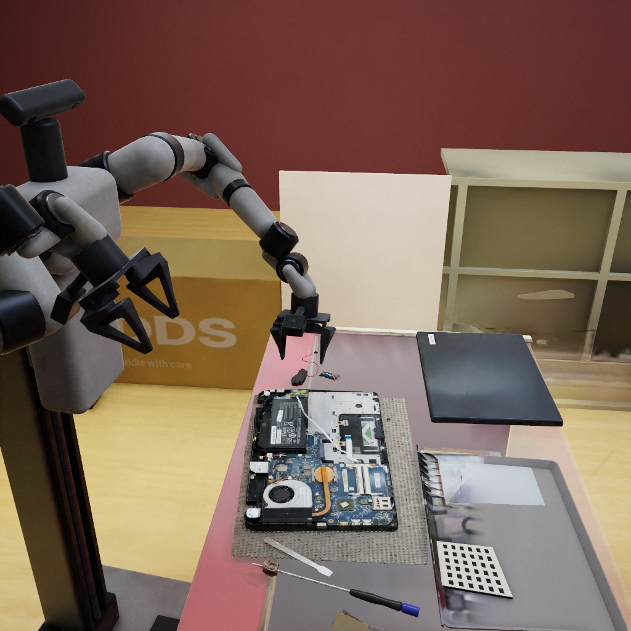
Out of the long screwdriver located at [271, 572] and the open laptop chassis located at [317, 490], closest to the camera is the long screwdriver.
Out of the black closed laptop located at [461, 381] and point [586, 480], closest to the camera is the black closed laptop located at [461, 381].
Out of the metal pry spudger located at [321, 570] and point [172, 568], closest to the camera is the metal pry spudger located at [321, 570].
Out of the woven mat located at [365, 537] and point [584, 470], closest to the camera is the woven mat located at [365, 537].
